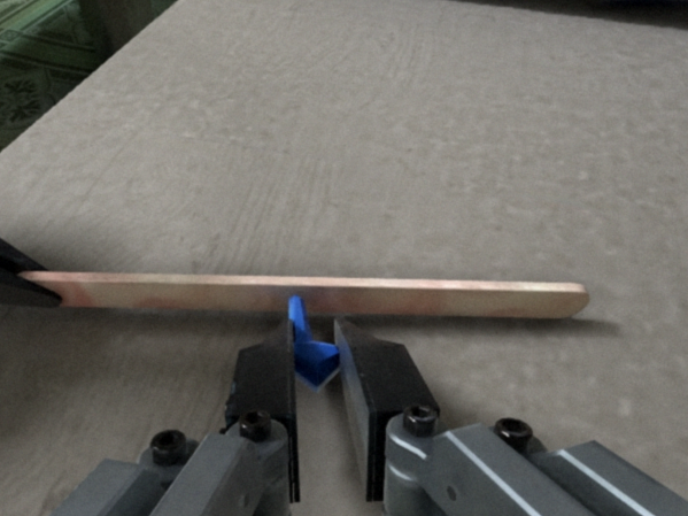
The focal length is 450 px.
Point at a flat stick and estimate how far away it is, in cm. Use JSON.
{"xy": [140, 284], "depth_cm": 14.1}
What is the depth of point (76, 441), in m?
0.132
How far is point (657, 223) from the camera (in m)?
0.174
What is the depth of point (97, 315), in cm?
15.7
